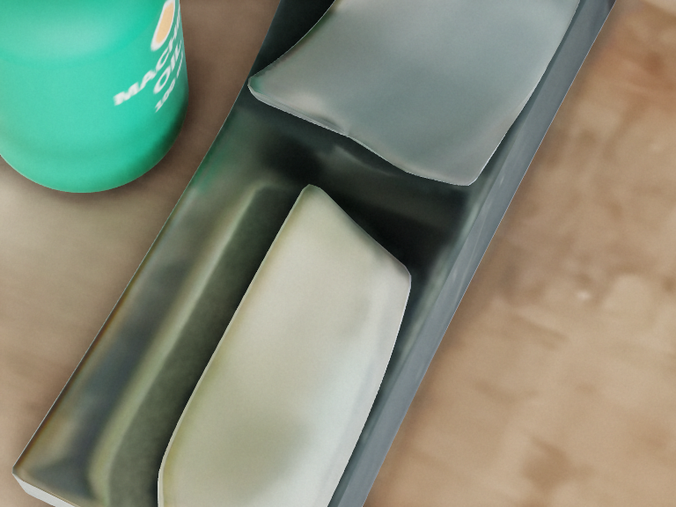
depth of the surface at (532, 296) ... 61 cm.
the surface at (297, 96) camera distance ... 59 cm.
true distance the surface at (297, 96) to the surface at (61, 132) ... 5 cm.
camera depth of the surface at (331, 505) ... 57 cm.
the surface at (233, 450) distance from viewpoint ... 56 cm.
depth of the surface at (402, 450) ... 60 cm.
Euclidean the surface at (532, 296)–the surface at (655, 202) ... 4 cm.
depth of the surface at (61, 132) ... 58 cm.
